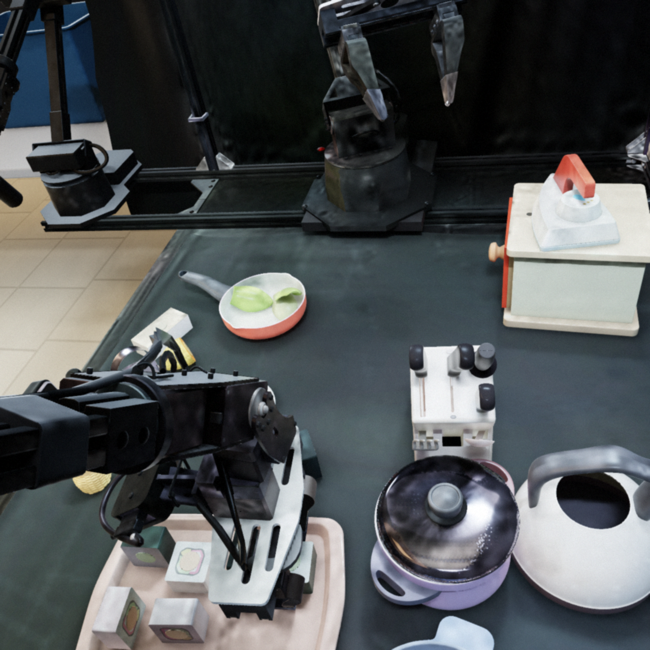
Question: What distance is the spot at 160,152 from the camera at?
a: 580 mm
b: 1197 mm
Answer: b: 1197 mm

Question: What distance is the dark pot lid near 475,510 from the camera at?
a: 473 mm
b: 1011 mm
c: 222 mm
d: 104 mm
Answer: a: 473 mm

Question: What distance is the toy iron near 590,222 from the camera at?
a: 627 mm
b: 293 mm
Answer: a: 627 mm

Question: What distance is the spot at 340,284 from the camera at?
a: 3206 mm
b: 427 mm
c: 1638 mm
d: 836 mm
Answer: d: 836 mm

Question: What distance is the purple pot near 403,580 from the camera at?
a: 464 mm
b: 757 mm
Answer: a: 464 mm

Question: What distance is the spot at 238,475 from the camera at?
a: 412 mm
b: 746 mm
Answer: a: 412 mm

Question: what is distance between the purple pot near 403,580 and the spot at 160,152
a: 993 mm
b: 460 mm
Answer: a: 993 mm

Question: What distance is there between the dark pot lid near 475,510 and the toy iron near 590,222?
a: 565 mm
b: 338 mm
Answer: b: 338 mm

